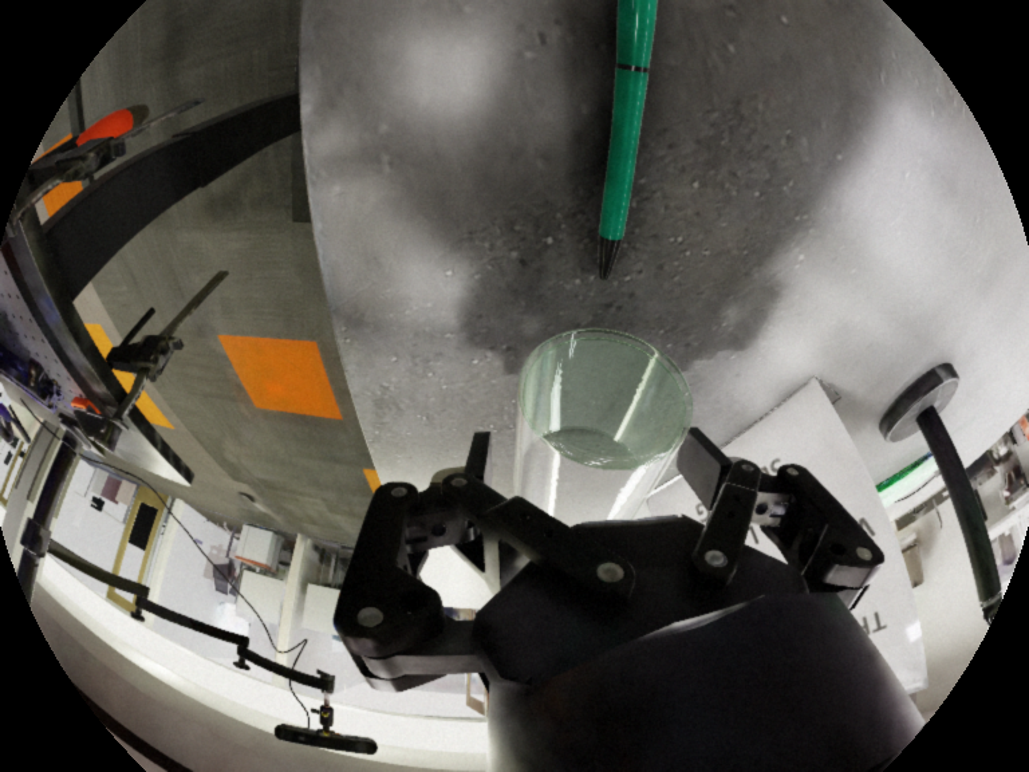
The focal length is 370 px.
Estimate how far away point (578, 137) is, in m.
0.108
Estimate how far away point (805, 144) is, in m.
0.093
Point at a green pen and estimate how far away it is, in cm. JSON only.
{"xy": [634, 58], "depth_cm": 7.4}
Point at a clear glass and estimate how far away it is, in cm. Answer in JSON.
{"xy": [586, 459], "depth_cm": 12.8}
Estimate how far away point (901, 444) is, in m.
0.306
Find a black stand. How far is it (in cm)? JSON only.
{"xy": [921, 396], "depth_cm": 19.4}
